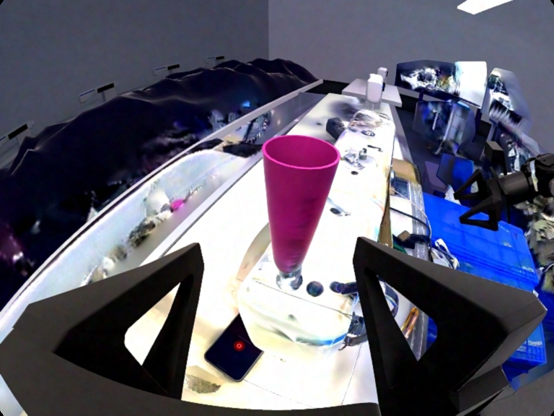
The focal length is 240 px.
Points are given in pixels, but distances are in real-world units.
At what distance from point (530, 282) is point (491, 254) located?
0.875 ft

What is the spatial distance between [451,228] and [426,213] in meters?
0.140

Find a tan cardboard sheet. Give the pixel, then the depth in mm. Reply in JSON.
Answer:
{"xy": [408, 170], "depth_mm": 778}

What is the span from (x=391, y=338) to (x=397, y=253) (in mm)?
33

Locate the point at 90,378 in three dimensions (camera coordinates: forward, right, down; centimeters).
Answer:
(2.0, -2.7, 2.5)

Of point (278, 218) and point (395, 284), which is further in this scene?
point (278, 218)

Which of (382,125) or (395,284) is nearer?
(395,284)

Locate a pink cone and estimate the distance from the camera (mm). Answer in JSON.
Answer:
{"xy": [288, 201], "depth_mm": 107}

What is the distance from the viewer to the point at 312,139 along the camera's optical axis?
0.392 ft

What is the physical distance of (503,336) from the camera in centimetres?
2.2

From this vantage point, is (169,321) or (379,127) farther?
(379,127)

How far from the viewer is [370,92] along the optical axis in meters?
1.110

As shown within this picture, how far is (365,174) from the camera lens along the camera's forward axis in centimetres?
29.6

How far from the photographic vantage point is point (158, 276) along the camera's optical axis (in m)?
0.062

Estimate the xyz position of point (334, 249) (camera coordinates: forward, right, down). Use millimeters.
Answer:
(198, 49, 36)

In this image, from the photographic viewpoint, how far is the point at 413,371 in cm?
4.6

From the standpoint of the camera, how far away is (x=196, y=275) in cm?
9.3

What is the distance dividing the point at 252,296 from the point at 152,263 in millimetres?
110

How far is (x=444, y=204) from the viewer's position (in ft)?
3.279
